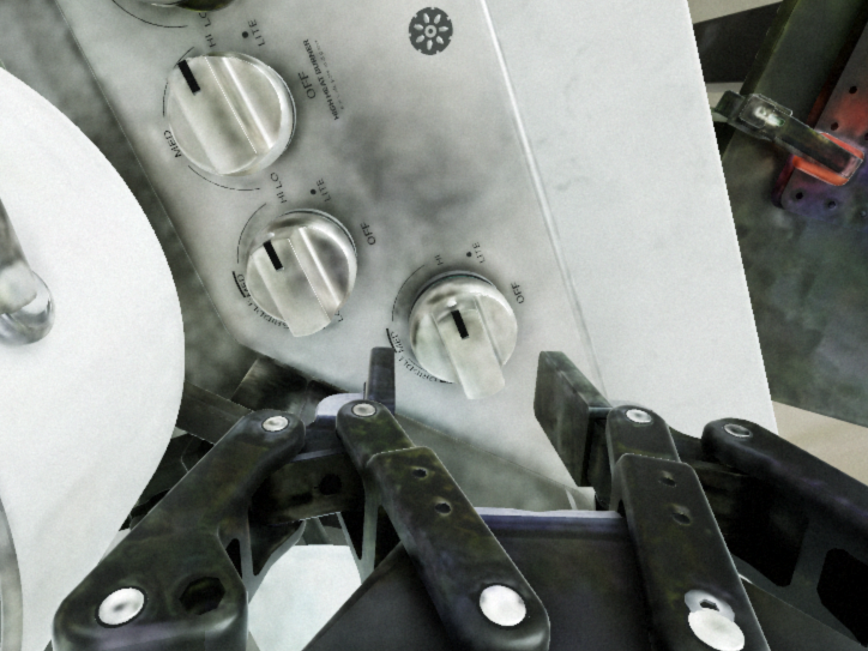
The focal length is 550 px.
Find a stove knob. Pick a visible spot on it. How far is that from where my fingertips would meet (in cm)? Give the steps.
Where the fingertips would meet: at (465, 374), depth ~ 17.0 cm
Stove knob: at (208, 115), depth ~ 17.4 cm
Ahead = object depth - fingertip depth = 17.4 - 17.0 = 0.4 cm
Right of the fingertips ~ -8.0 cm
Down from the fingertips ~ -8.1 cm
Straight-line distance = sqrt(ahead**2 + right**2 + down**2) = sqrt(0.4**2 + (-8.0)**2 + (-8.1)**2) = 11.4 cm
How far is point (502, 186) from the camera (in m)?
0.22
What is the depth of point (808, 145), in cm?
37.0
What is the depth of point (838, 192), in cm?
40.3
